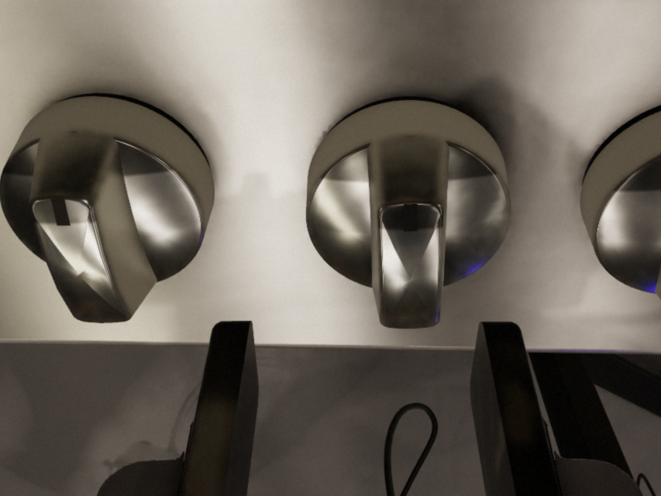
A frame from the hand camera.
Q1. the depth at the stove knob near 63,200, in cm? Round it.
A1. Close to 16 centimetres.

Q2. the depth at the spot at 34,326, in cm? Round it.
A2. Close to 24 centimetres.

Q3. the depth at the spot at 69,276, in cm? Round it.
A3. Close to 17 centimetres.

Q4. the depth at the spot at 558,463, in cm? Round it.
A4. Close to 11 centimetres.

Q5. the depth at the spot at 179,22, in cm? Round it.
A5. Close to 17 centimetres.

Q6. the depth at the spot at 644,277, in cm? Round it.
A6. Close to 19 centimetres.

